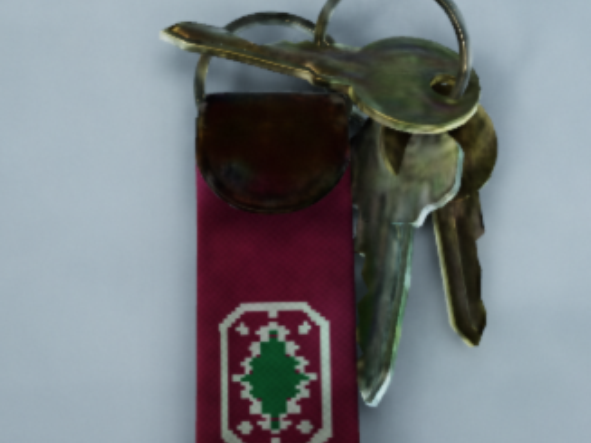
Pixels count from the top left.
**Question:** What's the camera depth reading for the spot at pixel (268, 181)? Round it.
**Answer:** 20 cm

**Question:** Determine the distance from the spot at pixel (246, 398) to the spot at pixel (570, 93). Round it.
**Answer:** 9 cm

**Question:** Work out how far the spot at pixel (570, 93) is from the camera's viewpoint. Round it.
**Answer:** 22 cm

**Question:** what's the real distance the spot at pixel (221, 355) to the spot at pixel (320, 319)
Round it.
**Answer:** 2 cm

**Question:** From this vantage point, how far off is the spot at pixel (221, 355)? Round it.
**Answer:** 19 cm

**Question:** Checking: how far is the spot at pixel (246, 398) from my camera right now? Round it.
**Answer:** 19 cm

